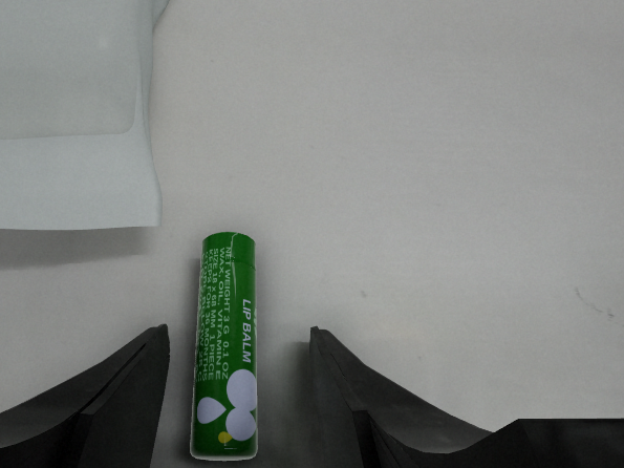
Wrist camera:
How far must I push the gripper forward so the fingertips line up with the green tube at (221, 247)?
2.4 centimetres
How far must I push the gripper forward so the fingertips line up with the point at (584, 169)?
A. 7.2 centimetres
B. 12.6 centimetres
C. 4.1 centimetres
A. 7.2 centimetres
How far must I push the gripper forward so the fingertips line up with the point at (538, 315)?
1.2 centimetres
